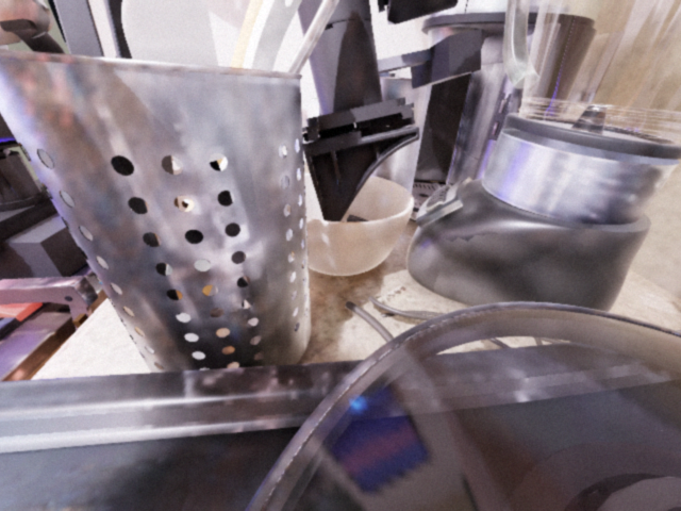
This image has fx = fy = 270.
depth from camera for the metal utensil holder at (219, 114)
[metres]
That's 0.097 metres.
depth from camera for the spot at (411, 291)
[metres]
That's 0.278 metres.
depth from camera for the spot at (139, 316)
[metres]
That's 0.137 metres.
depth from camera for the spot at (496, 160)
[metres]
That's 0.231 metres.
